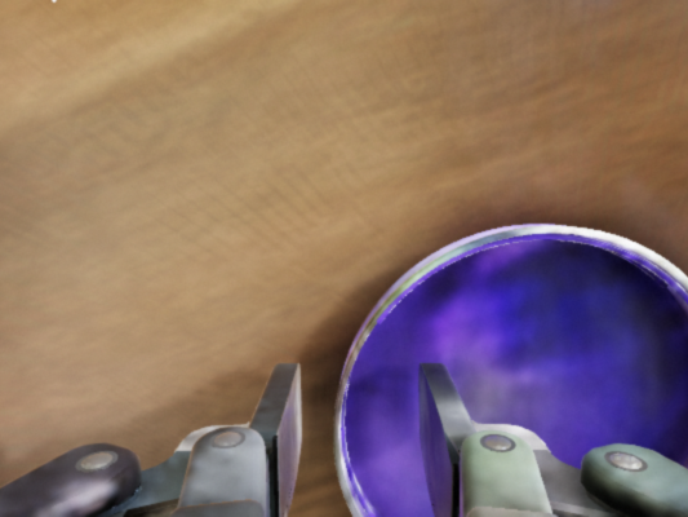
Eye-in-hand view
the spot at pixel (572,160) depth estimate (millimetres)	130
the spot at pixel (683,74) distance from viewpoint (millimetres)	125
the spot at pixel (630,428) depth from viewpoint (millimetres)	139
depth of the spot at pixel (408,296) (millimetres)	134
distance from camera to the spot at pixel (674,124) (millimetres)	127
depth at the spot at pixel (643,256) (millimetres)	123
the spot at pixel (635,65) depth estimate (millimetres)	125
